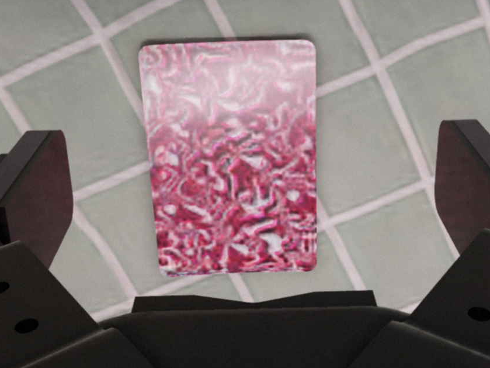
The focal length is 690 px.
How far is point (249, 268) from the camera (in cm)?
25.0
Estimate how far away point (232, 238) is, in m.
0.24
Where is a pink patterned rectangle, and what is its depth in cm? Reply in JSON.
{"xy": [193, 94], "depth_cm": 22.6}
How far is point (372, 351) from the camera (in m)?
0.07
